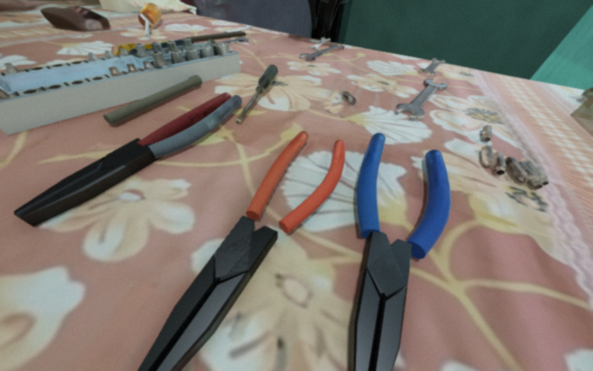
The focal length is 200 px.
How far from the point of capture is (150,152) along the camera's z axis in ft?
0.42

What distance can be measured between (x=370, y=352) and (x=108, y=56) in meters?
0.30

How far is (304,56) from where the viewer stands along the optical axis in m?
0.32

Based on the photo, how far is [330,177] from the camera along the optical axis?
0.12m

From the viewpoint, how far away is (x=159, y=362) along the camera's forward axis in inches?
2.49

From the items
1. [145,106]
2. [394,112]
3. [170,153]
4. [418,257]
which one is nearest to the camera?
[418,257]

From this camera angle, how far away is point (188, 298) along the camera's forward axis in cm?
7.5

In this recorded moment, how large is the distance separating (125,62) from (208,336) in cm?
25.9

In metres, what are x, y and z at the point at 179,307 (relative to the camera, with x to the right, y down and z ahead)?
(-0.042, 0.043, 0.072)

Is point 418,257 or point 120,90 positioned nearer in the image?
point 418,257

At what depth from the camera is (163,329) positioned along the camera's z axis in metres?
0.07

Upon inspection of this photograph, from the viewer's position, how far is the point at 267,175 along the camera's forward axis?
0.12m

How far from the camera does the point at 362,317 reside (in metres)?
0.07

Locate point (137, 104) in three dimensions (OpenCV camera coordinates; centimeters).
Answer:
(-13.0, -6.6, 16.7)

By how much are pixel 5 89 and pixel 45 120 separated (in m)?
0.04

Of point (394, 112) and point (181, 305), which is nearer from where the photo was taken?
point (181, 305)

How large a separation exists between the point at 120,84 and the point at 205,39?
0.765ft
